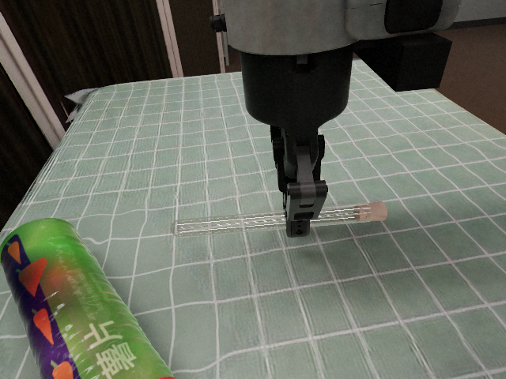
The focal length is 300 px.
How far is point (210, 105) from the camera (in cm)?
61.6
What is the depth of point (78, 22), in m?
0.72
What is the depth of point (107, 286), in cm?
24.3
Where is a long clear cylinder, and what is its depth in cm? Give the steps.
Pixel: (200, 229)
Opposite edges: (227, 214), (229, 233)
Apparent size = √((229 - 227)² + (233 - 214)²) = 19 px
Physical size ≈ 1.9 cm
Depth = focal length × physical size / apparent size = 300 × 1.9 / 19 = 30.0 cm
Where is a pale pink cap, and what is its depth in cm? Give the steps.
Pixel: (377, 206)
Opposite edges: (377, 201), (379, 220)
Apparent size = √((379 - 377)² + (220 - 201)²) = 19 px
Physical size ≈ 1.9 cm
Depth = focal length × physical size / apparent size = 300 × 1.9 / 19 = 30.0 cm
